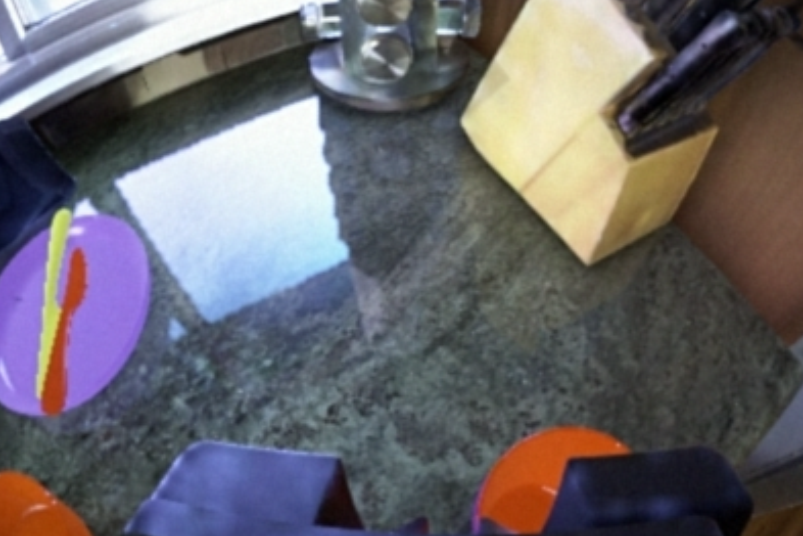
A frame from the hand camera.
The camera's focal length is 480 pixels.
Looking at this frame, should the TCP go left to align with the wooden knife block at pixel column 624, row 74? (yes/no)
No
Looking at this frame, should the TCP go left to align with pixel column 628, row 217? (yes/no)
No
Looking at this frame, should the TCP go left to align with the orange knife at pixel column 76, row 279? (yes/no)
Yes
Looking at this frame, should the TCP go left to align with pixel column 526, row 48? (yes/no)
No
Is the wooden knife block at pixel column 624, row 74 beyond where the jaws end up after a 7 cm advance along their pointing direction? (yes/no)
Yes
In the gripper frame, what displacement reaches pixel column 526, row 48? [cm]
4.8 cm to the right, 17.1 cm up, 22.9 cm forward
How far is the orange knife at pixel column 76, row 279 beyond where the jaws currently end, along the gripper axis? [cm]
18.4 cm
